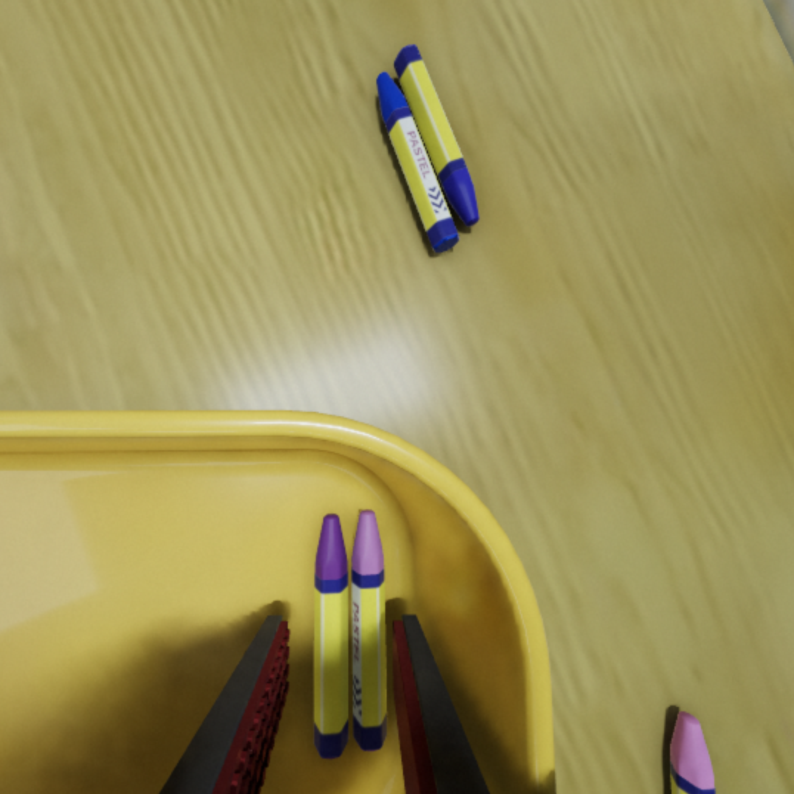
How far away along the pointing direction is the spot at (106,715) from the gripper fingertips? (in cm) Roughly is fine. Number only. 1
To aim at the spot at (106,715), where should the TCP go, across and up or down? (in cm) Roughly is fine. Number only. Use signs: + is right and down. -8, 3
What distance is the spot at (365,666) from the camera at? (in cm) Roughly is fine. Number only. 10
